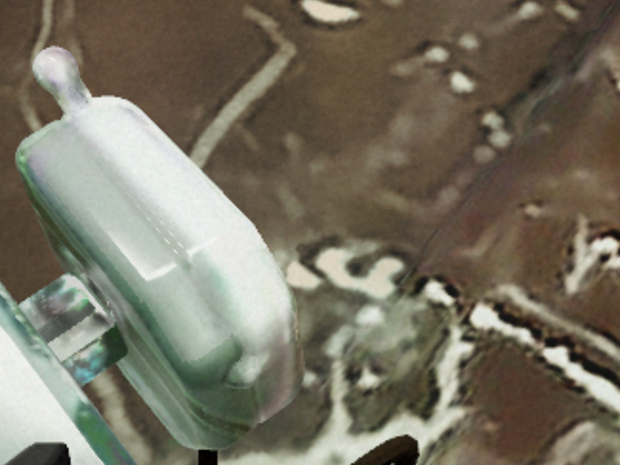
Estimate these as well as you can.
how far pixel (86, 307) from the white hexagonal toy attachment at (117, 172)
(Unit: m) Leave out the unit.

0.025

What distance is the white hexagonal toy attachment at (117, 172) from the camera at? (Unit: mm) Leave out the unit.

193

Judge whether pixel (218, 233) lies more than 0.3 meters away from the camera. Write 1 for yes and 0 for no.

0

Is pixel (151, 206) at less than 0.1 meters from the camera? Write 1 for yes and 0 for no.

0

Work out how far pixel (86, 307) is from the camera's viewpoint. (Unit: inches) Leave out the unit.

8.2

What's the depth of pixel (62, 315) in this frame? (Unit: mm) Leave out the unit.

208

